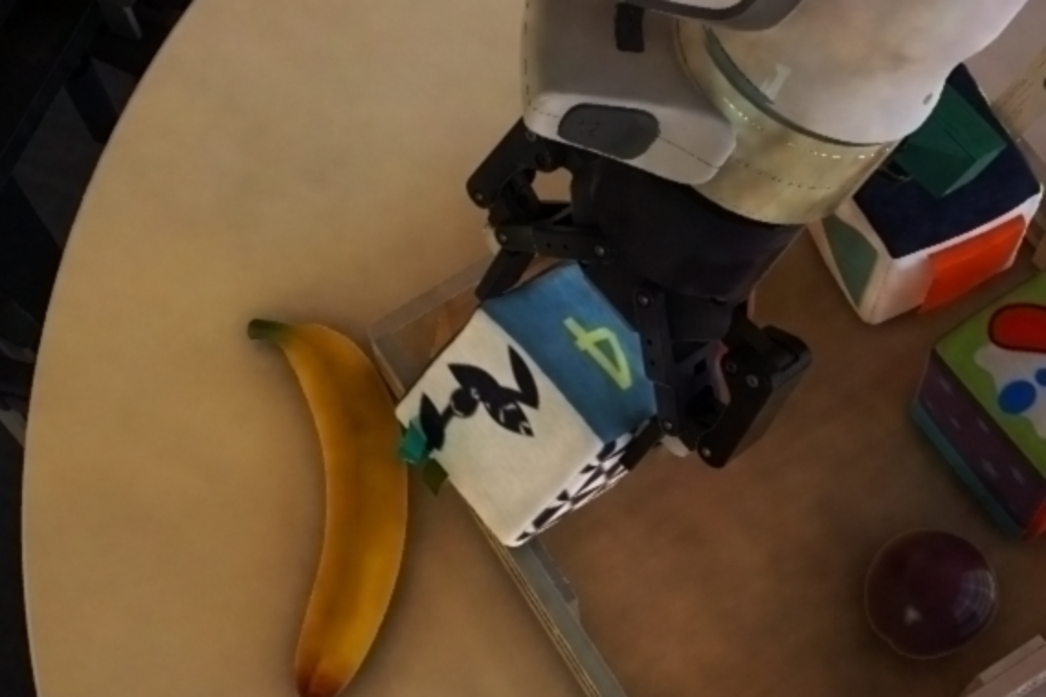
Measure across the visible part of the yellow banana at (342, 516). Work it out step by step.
Physical size ≈ 15.6 cm
Edge pixels: (317, 324), (362, 660)
Size in pixels = √((362 − 317)² + (660 − 324)²) = 339 px
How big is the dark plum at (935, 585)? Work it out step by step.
Physical size ≈ 5.4 cm
Edge pixels: (883, 638), (975, 546)
Size in pixels = √((975 − 883)² + (638 − 546)²) = 130 px
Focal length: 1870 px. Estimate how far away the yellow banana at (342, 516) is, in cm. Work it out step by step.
Distance = focal length × physical size ÷ size in pixels = 1870 × 15.6 ÷ 339 = 86.1 cm
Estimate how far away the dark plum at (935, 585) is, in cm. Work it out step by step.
Distance = focal length × physical size ÷ size in pixels = 1870 × 5.4 ÷ 130 = 77.7 cm
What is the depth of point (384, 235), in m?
0.913
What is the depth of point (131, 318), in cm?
90.7
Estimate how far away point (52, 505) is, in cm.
87.2
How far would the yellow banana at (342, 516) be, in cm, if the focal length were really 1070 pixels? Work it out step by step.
Distance = focal length × physical size ÷ size in pixels = 1070 × 15.6 ÷ 339 = 49.2 cm
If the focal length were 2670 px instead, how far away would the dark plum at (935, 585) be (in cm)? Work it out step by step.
Distance = focal length × physical size ÷ size in pixels = 2670 × 5.4 ÷ 130 = 110.9 cm
